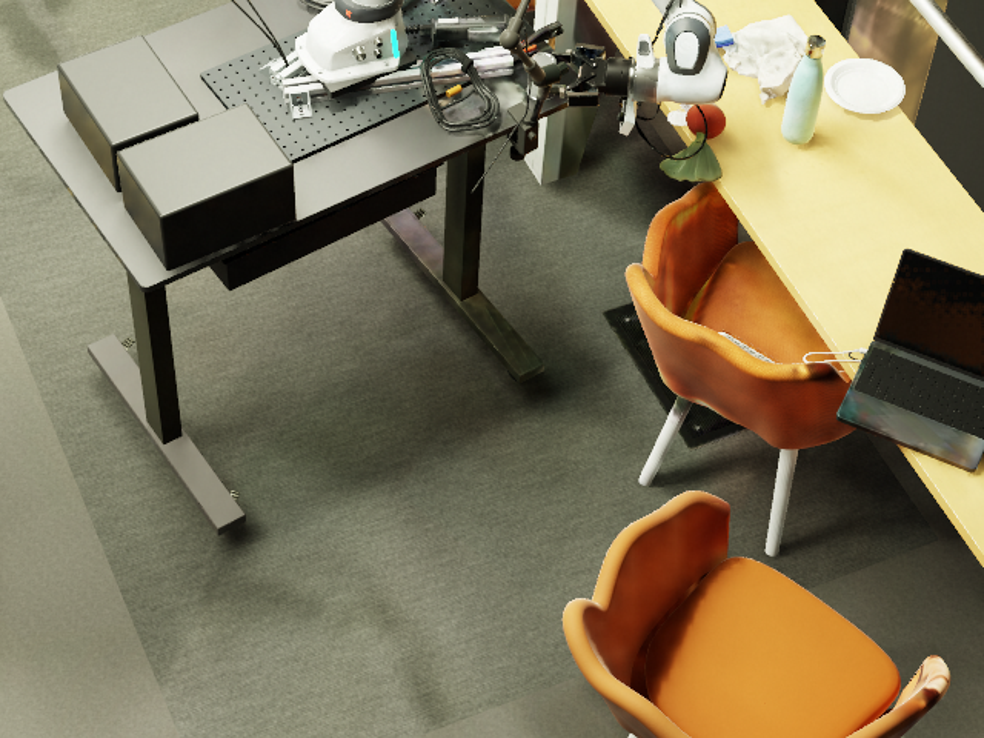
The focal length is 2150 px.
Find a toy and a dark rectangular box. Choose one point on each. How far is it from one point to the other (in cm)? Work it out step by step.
Toy: at (678, 171), depth ≈ 438.7 cm
Dark rectangular box: at (231, 194), depth ≈ 388.9 cm
Difference across the image ≈ 85.8 cm
Depth difference = 438.7 - 388.9 = 49.8 cm
Distance = sqrt(difference across the image^2 + depth difference^2) = sqrt(85.8^2 + 49.8^2) = 99.2 cm
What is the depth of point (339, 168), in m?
4.130
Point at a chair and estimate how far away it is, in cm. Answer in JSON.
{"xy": [669, 634], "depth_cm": 404.6}
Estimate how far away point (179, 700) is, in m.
4.420
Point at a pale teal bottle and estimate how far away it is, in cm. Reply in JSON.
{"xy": [798, 128], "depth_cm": 440.8}
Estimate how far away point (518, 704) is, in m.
4.446
